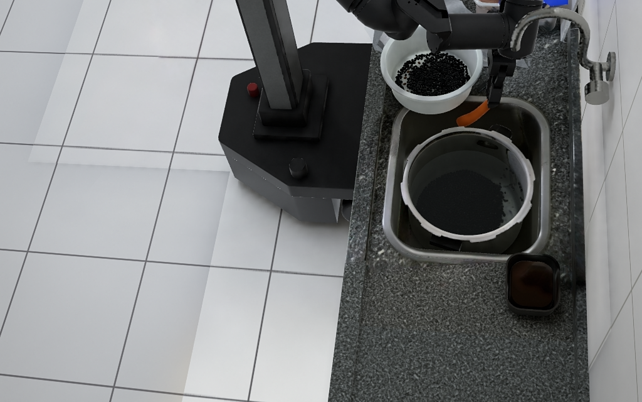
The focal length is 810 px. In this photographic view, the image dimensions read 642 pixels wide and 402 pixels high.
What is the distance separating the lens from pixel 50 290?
9.218ft

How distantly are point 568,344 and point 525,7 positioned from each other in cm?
71.3

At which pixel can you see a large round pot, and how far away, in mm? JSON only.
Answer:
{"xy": [462, 201], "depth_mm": 2012}

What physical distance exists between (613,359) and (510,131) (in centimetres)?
77.7

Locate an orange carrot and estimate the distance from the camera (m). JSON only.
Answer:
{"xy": [473, 118], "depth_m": 2.034}

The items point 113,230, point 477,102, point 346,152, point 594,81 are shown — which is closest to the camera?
point 594,81

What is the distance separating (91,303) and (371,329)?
1.323 m

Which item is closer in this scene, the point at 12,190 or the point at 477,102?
the point at 477,102

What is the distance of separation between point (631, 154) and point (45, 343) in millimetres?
2067

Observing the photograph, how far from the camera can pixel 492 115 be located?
2087mm

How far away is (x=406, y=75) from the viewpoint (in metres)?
2.110

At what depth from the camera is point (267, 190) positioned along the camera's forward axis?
2752mm

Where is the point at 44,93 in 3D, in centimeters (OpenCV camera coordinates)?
(-110.9, -42.8, 324.3)

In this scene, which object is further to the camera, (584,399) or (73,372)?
(73,372)

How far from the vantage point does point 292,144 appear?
2.630m

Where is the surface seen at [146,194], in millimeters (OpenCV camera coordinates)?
(-637, -24, 2952)

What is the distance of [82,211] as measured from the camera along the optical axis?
294.9cm

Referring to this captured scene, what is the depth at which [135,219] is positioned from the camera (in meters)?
2.906

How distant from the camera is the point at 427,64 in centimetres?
212.3
